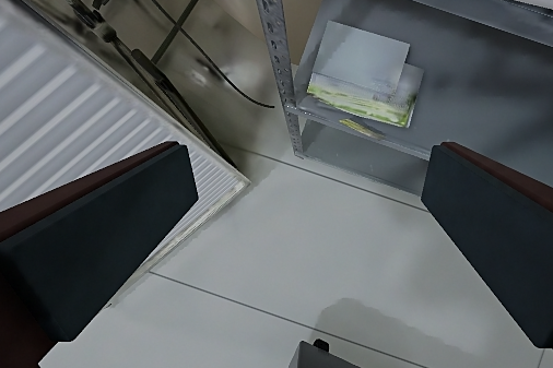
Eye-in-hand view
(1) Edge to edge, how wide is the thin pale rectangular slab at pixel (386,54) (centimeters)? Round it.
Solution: I'd put it at 13 cm.
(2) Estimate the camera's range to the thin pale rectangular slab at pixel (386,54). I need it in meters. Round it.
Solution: Roughly 0.62 m.
